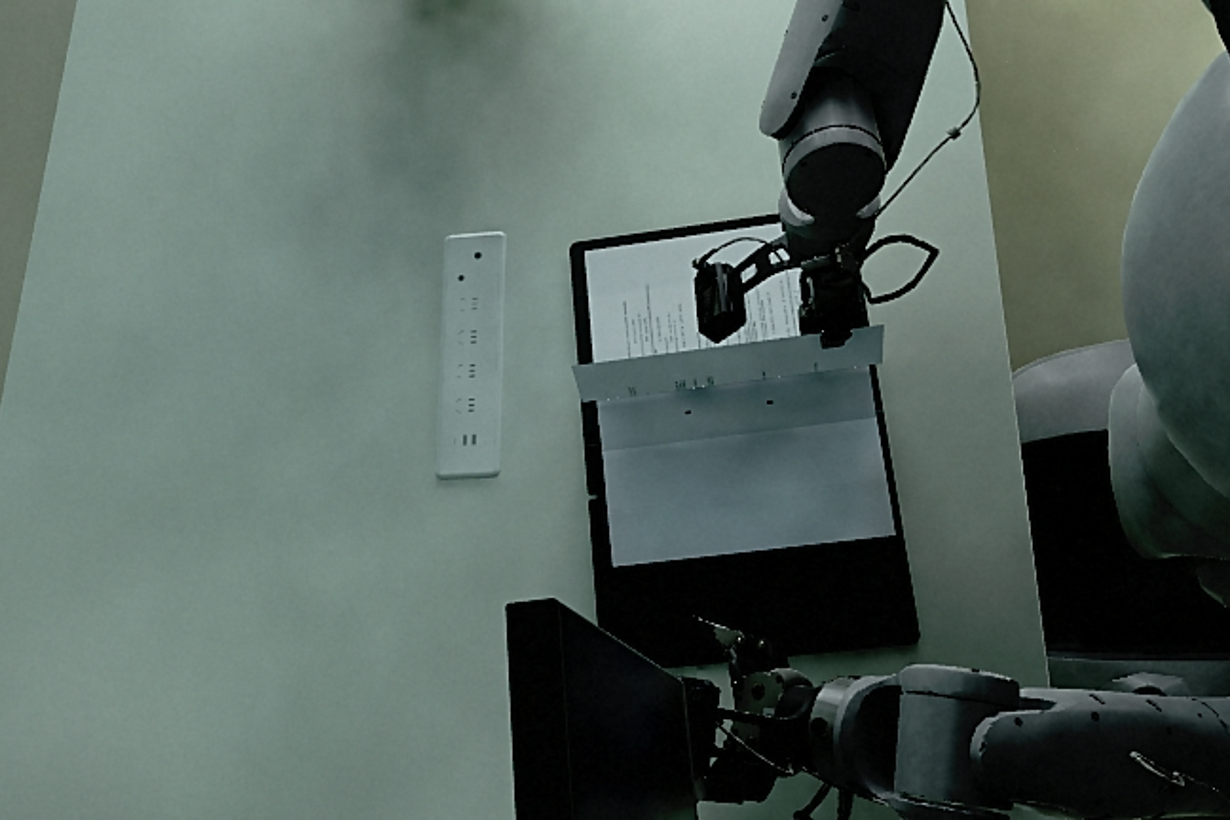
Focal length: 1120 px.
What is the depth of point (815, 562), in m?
1.16
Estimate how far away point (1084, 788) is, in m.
0.71
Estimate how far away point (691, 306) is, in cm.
126.3
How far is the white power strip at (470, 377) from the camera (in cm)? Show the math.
Actual span: about 29.8 cm
Edges: (467, 477), (476, 233)
Span in pixels = sqrt((476 - 467)^2 + (477 - 233)^2) = 244 px
Distance from the camera = focal length * actual span / span in pixels = 1120 * 29.8 / 244 = 136.8 cm
